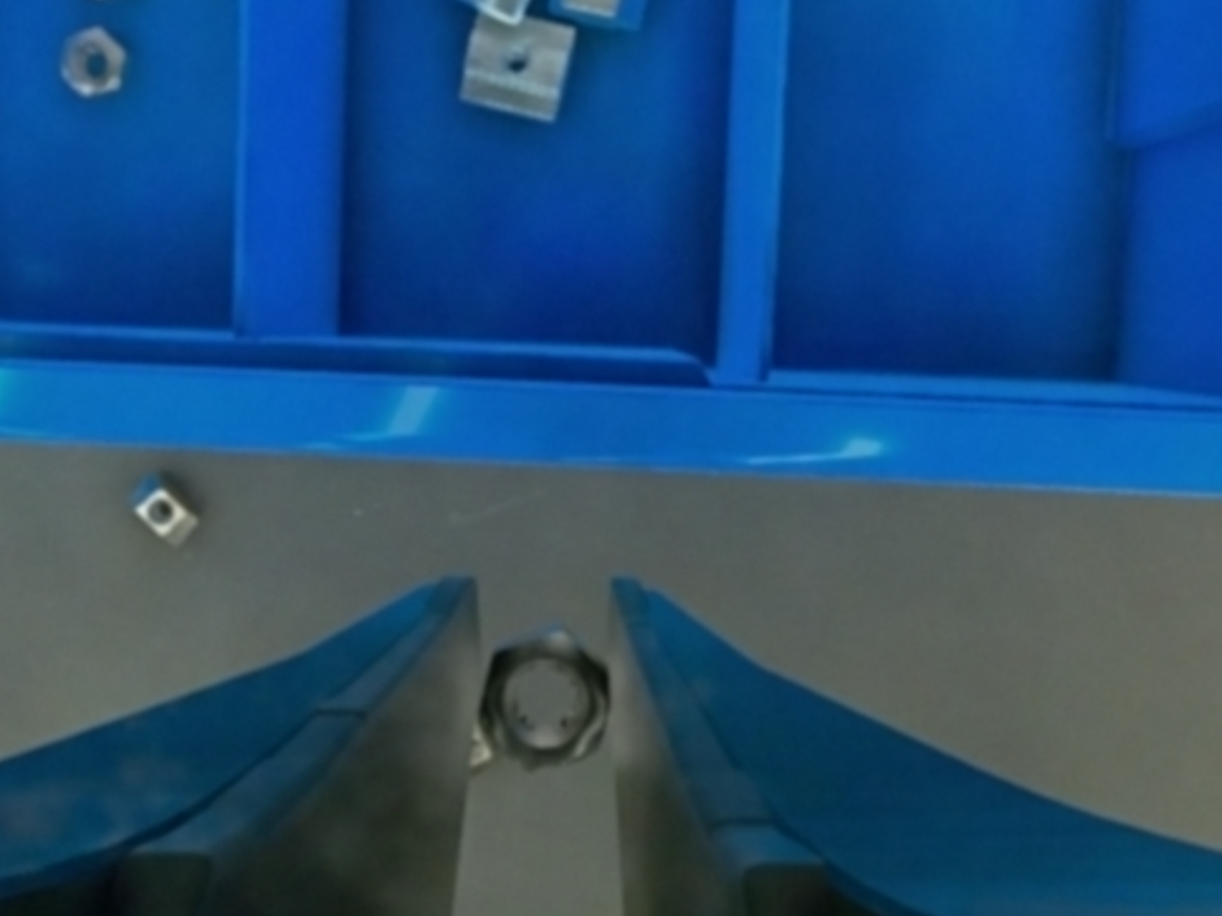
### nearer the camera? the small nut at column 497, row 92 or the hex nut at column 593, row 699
The hex nut

